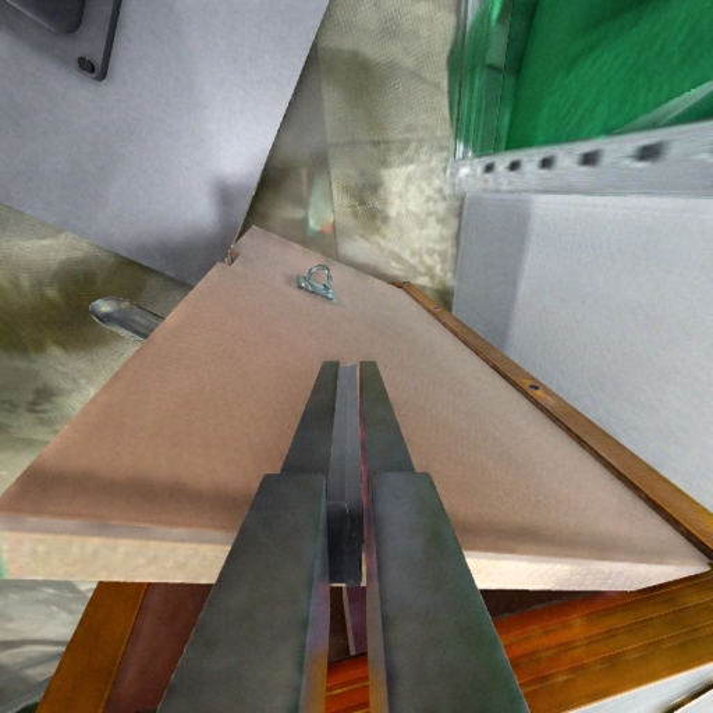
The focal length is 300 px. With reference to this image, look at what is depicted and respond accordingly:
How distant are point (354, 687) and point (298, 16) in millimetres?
454

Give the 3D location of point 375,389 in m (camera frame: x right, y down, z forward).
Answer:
(0.004, 0.007, 0.061)

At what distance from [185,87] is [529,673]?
0.453 m

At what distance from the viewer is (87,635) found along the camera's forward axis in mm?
95

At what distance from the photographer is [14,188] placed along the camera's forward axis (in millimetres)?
299

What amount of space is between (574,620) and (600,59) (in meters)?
0.306

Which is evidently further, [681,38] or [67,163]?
[67,163]

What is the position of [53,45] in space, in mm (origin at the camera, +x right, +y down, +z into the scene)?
(-252, -259, 252)

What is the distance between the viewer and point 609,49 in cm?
18.9

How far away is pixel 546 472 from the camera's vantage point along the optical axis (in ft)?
0.395

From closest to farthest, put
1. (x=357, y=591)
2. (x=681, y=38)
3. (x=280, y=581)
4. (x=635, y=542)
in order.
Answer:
(x=280, y=581), (x=635, y=542), (x=681, y=38), (x=357, y=591)

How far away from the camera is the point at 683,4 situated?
0.149 m

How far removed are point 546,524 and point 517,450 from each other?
0.039 m

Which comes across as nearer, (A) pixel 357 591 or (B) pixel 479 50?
(A) pixel 357 591

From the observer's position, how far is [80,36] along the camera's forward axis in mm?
253

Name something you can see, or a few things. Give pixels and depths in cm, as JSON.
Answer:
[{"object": "metal shelf rack", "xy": [641, 152], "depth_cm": 17.9}]

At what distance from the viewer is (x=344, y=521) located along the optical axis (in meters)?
0.036

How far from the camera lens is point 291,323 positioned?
5.52 inches
